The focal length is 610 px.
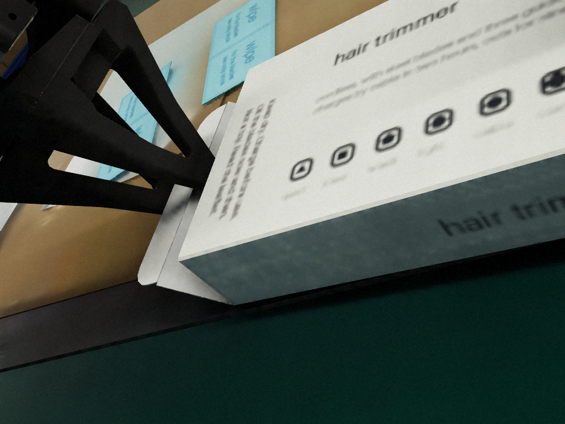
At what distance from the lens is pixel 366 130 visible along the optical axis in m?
0.19

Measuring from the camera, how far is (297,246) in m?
0.19

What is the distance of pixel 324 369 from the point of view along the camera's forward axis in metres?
0.19

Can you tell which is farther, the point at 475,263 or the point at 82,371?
the point at 82,371

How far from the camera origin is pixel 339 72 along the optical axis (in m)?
0.22

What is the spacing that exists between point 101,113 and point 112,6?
54mm

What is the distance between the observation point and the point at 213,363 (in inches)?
8.72

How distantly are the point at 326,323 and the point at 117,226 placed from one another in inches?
6.96

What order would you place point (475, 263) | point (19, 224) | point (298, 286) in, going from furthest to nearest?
1. point (19, 224)
2. point (298, 286)
3. point (475, 263)

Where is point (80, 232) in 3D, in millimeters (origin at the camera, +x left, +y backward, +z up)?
(120, -365, -12)

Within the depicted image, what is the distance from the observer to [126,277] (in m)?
0.30

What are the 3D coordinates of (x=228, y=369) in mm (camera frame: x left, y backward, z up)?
(19, -215, -55)

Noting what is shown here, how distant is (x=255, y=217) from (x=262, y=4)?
251mm

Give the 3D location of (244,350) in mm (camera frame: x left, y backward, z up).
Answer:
(13, -216, -49)

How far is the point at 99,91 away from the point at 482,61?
0.42m

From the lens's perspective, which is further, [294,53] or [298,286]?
[294,53]

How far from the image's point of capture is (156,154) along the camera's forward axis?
9.29 inches

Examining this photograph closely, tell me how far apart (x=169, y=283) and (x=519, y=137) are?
0.452 ft

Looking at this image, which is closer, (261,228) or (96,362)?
(261,228)

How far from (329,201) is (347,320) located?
0.134 feet

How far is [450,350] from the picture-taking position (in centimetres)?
16.6

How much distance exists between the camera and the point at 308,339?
0.20 meters

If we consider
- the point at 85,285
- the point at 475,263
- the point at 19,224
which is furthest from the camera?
the point at 19,224
